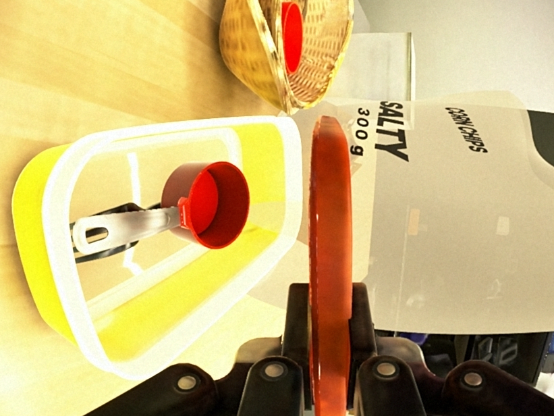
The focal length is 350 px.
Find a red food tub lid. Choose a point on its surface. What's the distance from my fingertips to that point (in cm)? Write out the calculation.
Where the fingertips would meet: at (327, 309), depth ≈ 11.5 cm
Red food tub lid: at (329, 398), depth ≈ 10.0 cm
Ahead = object depth - fingertip depth = 10.0 - 11.5 = -1.5 cm
Right of the fingertips ≈ 0.1 cm
Down from the fingertips ≈ 2.6 cm
Distance = √(ahead² + right² + down²) = √((-1.5)² + 0.1² + 2.6²) = 3.0 cm
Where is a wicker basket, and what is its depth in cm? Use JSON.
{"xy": [245, 13], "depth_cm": 23.5}
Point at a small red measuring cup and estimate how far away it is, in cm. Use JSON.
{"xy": [198, 192], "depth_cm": 25.3}
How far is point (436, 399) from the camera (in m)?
0.065
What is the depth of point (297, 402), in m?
0.061
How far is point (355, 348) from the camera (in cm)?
8.0
